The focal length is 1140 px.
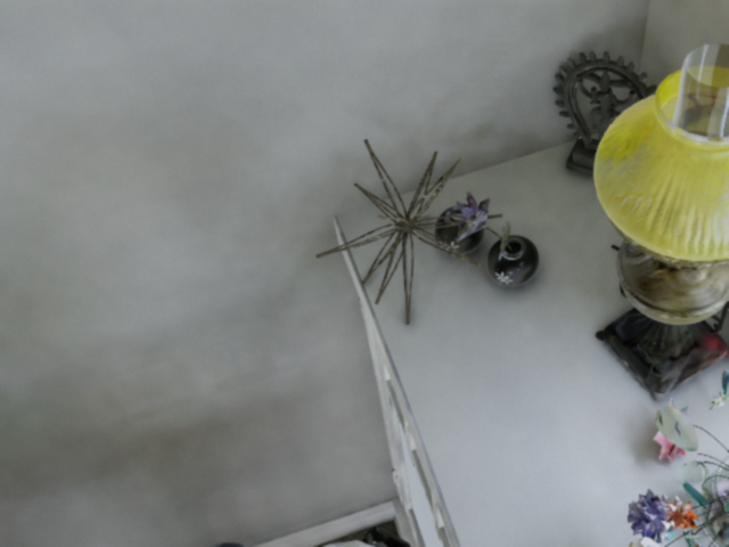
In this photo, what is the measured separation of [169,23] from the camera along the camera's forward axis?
49.34 inches

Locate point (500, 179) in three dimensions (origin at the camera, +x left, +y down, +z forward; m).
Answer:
(-0.194, -0.134, 1.621)

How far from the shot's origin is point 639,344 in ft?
4.63

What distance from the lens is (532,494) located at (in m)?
1.35

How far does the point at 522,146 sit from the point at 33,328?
73.8cm

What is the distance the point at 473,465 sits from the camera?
137.7 cm

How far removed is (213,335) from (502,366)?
1.669ft

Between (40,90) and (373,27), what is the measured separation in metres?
0.39

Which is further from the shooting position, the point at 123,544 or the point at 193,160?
the point at 123,544

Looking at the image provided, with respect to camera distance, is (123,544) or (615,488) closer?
(615,488)

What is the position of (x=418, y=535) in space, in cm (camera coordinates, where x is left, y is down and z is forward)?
(-10.8, 52.3, 227.3)

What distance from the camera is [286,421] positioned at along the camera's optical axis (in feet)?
6.67

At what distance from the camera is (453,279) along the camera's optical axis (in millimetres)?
1532

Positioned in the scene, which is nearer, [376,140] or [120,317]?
[376,140]

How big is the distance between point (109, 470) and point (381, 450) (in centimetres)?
54.6

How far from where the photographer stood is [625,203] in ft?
3.68

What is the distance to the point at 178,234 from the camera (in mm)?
1538
